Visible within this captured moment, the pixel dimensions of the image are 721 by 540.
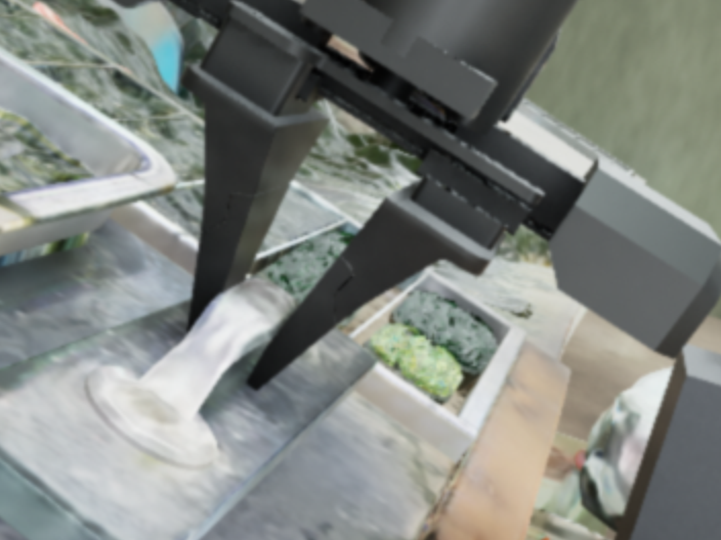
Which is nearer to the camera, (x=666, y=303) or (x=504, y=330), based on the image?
(x=666, y=303)

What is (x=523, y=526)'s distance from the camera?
1.700 ft

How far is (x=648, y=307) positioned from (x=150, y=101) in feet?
1.819

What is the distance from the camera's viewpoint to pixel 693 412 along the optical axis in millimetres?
878

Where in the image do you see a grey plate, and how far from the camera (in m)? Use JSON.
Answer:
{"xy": [150, 399], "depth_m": 0.265}

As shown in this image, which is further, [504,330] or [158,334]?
[504,330]

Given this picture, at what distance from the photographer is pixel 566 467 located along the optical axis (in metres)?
2.091

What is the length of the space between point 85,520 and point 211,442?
0.193 ft

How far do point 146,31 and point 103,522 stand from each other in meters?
1.834

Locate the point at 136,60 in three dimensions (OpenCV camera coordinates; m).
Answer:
(-0.315, -0.295, 1.638)

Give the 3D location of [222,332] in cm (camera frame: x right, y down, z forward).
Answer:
(-3.4, 1.5, 28.9)

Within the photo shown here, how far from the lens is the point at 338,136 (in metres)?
2.243

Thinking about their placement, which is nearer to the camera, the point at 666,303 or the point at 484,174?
the point at 666,303

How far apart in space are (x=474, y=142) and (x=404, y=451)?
18.0cm

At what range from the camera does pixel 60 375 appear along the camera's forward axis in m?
0.260

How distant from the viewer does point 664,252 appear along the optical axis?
0.272m

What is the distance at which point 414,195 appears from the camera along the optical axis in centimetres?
29.6

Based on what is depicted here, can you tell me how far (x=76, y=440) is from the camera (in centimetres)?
23.8
